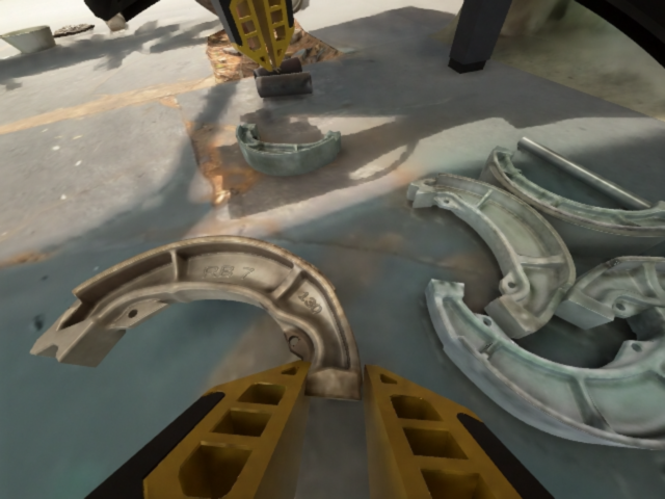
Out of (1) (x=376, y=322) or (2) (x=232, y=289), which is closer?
(2) (x=232, y=289)

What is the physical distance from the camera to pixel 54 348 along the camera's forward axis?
0.283 feet

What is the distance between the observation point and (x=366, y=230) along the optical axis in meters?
0.182

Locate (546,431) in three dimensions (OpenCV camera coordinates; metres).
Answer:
(0.099, 0.084, 0.102)

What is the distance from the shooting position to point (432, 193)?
0.172 meters

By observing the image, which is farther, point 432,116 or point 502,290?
point 432,116

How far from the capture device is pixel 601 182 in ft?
0.584

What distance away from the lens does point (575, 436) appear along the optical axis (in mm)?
91

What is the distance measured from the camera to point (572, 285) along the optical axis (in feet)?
0.383

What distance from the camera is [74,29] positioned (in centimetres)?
85.6

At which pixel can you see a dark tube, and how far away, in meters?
(300, 82), 0.326 meters

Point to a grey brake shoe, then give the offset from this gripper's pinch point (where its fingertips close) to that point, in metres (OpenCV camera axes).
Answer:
(529, 258), offset (0.117, -0.044, 0.045)

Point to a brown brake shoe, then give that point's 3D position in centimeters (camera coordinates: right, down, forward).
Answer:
(289,291), at (-1.9, 1.9, 10.0)

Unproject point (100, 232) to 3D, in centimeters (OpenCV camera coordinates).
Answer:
(-21.8, -1.6, 20.8)

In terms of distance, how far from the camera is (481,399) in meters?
0.113

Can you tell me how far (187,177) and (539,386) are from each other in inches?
12.93

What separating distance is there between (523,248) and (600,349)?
6.3 cm

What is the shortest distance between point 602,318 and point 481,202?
90 mm

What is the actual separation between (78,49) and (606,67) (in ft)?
4.239

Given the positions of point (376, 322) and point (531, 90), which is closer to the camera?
point (376, 322)
